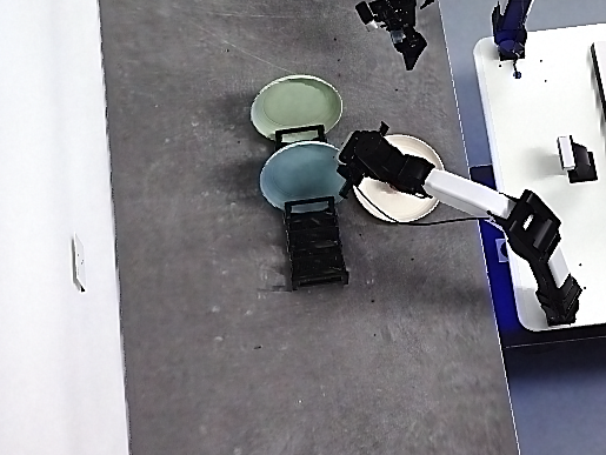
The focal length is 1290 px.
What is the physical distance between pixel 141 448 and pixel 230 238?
18.49 inches

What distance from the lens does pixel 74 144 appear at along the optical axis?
2.345 meters

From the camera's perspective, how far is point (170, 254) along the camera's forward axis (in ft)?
8.956

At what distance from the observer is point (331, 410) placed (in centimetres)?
262.6

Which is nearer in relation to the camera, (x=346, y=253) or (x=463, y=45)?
(x=346, y=253)

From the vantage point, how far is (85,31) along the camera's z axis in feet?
8.727

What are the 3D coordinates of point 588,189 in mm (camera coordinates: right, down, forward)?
(608, -80, 2748)

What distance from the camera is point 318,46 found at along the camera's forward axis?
2.868m

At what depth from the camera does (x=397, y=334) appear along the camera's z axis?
2670mm

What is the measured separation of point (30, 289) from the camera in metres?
1.791

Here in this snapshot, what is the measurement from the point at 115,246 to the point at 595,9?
170.1 centimetres

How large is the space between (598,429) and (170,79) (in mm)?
1440

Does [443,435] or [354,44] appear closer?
[443,435]

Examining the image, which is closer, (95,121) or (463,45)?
(95,121)

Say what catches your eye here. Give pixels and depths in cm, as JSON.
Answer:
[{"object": "green plate", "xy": [318, 107], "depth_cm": 274.3}, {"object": "black plate rack", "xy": [311, 252], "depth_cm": 270.9}]

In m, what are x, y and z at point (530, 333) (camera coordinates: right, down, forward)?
(0.571, 0.265, 3.274)

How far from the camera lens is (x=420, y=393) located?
8.638ft

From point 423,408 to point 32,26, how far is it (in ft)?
3.692
